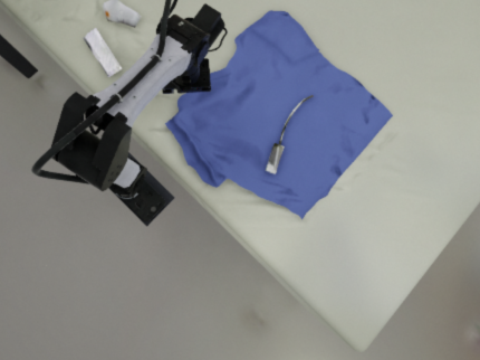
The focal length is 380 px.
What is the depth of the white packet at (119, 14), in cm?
97.4
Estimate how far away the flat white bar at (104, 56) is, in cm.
101.3
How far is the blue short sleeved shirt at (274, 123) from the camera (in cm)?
102.8
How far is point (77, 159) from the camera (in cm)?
53.3
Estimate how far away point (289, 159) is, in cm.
97.0
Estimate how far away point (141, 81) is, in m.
0.549
